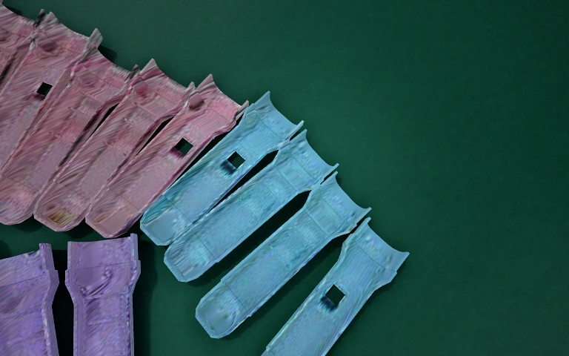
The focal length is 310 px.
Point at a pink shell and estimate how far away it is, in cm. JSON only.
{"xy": [59, 205], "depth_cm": 13.9}
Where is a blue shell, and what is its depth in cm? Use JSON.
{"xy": [361, 268], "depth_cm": 15.0}
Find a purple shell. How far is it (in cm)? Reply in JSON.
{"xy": [93, 273], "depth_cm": 13.2}
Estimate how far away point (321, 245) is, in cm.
14.0
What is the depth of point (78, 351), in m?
0.116
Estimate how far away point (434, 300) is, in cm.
15.2
